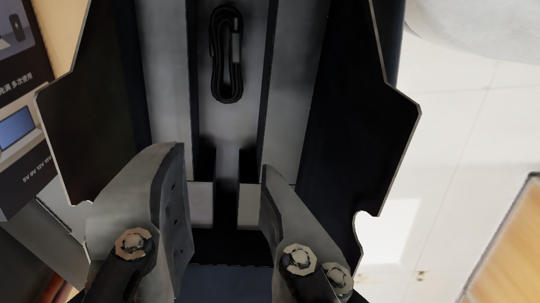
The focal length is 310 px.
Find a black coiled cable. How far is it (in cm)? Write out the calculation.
Position in the image: (214, 37)
Endpoints: (225, 4), (225, 103)
Size in pixels = 103 - 4 = 99 px
True size: about 6.1 cm
Distance from the camera = focal length * true size / size in pixels = 310 * 6.1 / 99 = 19.1 cm
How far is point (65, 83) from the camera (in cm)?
10.5
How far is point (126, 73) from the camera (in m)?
0.140
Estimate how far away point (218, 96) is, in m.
0.199
